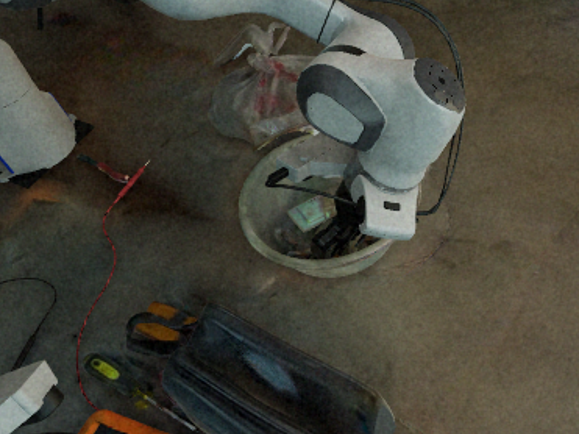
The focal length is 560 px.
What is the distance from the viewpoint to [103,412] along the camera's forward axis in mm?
736

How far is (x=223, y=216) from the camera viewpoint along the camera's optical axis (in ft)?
3.150

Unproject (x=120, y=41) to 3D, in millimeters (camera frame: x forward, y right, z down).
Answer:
(1360, -392, -416)

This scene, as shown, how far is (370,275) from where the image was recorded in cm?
83.4

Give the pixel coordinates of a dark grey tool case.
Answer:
[344, 430]

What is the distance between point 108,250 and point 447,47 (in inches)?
30.02

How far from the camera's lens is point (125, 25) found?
55.20 inches

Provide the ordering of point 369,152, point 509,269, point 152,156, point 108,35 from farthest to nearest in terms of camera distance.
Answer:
point 108,35 → point 152,156 → point 509,269 → point 369,152

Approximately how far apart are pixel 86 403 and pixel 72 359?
0.074m

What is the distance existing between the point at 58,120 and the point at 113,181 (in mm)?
171

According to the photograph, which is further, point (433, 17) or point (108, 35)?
point (108, 35)

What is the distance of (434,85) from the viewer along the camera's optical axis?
0.551 m

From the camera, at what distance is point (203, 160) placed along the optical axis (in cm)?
105.4

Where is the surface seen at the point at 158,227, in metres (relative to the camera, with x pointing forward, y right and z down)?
(0.972, -0.212, 0.014)

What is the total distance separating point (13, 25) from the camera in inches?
58.58

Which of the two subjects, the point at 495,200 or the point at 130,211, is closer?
the point at 495,200

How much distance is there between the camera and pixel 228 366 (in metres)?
0.657

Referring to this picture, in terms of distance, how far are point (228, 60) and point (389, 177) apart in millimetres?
565
